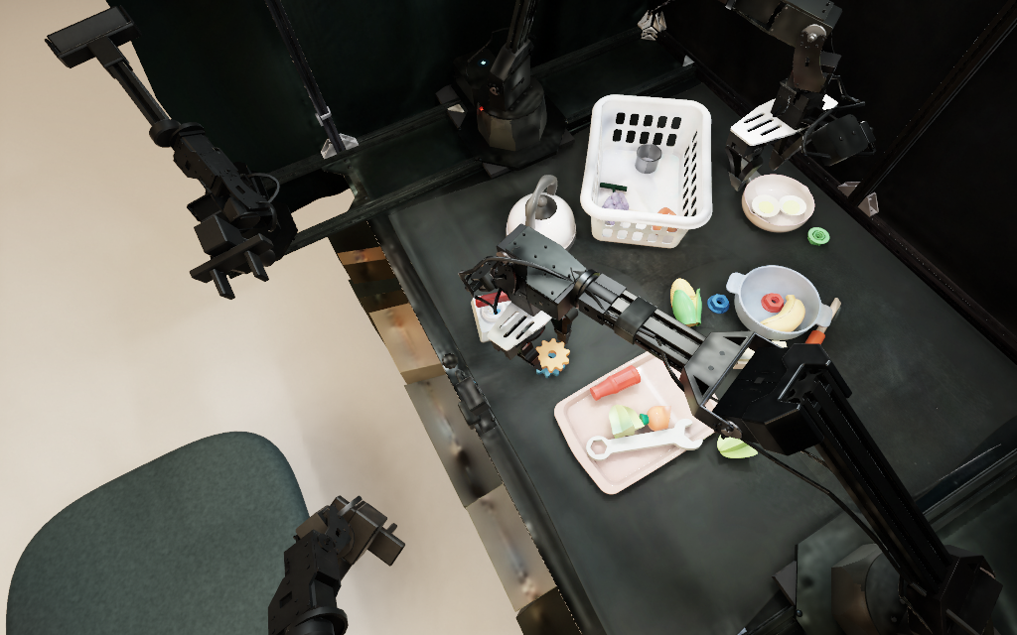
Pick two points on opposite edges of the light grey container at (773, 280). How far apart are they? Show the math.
Real span ~ 12.5 cm
Opposite edges: (737, 314), (815, 288)
Apparent span = sqrt((815 - 737)**2 + (314 - 288)**2) = 82 px
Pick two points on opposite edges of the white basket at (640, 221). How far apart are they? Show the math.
Real span ~ 26.8 cm
Opposite edges: (642, 244), (655, 97)
Apparent span = sqrt((655 - 642)**2 + (244 - 97)**2) = 148 px
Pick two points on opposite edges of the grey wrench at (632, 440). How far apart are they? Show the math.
Real span ~ 13.9 cm
Opposite edges: (586, 446), (684, 435)
Apparent span = sqrt((684 - 586)**2 + (446 - 435)**2) = 99 px
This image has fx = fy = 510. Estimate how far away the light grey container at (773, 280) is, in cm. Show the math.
Distance from the camera = focal length * real span / apparent span = 510 * 12.5 / 82 = 77.7 cm
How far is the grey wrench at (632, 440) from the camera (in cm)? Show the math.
Distance from the camera = focal length * real span / apparent span = 510 * 13.9 / 99 = 71.6 cm
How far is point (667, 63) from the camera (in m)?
1.109
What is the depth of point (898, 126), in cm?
78.3
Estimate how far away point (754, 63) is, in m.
0.965
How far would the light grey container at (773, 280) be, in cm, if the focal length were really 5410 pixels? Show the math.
Distance from the camera = focal length * real span / apparent span = 5410 * 12.5 / 82 = 824.7 cm
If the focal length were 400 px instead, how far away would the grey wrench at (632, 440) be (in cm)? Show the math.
Distance from the camera = focal length * real span / apparent span = 400 * 13.9 / 99 = 56.2 cm
